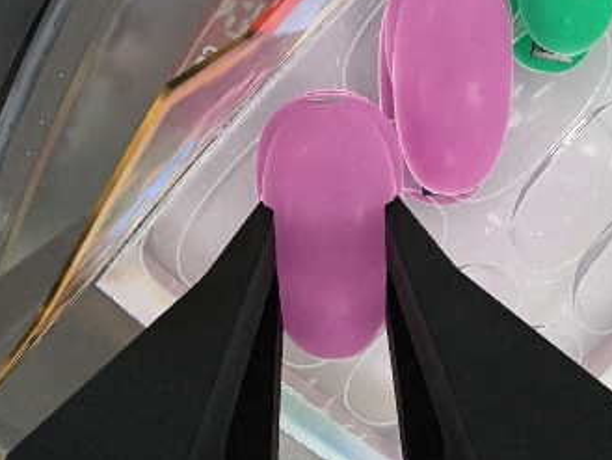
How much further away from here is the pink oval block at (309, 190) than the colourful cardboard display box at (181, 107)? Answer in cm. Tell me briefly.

Depth difference is 5.1 cm.

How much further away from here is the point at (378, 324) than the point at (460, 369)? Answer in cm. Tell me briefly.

Depth difference is 5.4 cm.

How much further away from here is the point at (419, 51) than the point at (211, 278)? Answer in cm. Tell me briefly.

Depth difference is 3.1 cm.

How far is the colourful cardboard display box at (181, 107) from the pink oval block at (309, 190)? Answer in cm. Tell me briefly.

approx 5.3 cm

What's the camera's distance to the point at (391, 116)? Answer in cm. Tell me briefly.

Maybe 13.4 cm.

